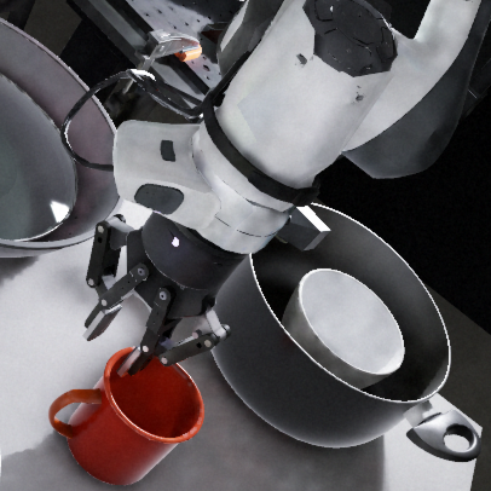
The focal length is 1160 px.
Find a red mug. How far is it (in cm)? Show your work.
Pixel: (99, 439)
Endpoints: (73, 457), (186, 371)
Size in the image = sqrt((186 - 73)**2 + (457 - 371)**2) = 142 px
True size ~ 11.5 cm
Depth = focal length * true size / size in the image = 1160 * 11.5 / 142 = 93.9 cm
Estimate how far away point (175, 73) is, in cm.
130.2
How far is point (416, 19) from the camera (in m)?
1.807
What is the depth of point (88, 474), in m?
0.942
